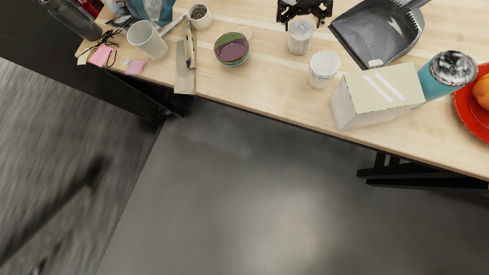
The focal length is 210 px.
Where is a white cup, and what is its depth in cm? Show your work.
Position in the image: (153, 44)
Opposite edges: (141, 51), (156, 30)
Span in the image = sqrt((156 - 141)^2 + (51 - 30)^2) = 26 px
Physical span: about 8.9 cm
Distance = focal length * physical span / span in the image = 210 * 8.9 / 26 = 71.9 cm
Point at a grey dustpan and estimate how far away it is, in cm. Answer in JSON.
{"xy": [379, 28], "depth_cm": 69.5}
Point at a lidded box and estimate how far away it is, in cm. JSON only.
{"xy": [385, 84], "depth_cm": 48.9}
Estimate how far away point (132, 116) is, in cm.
193.3
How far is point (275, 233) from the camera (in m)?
1.435
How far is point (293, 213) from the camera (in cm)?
144.8
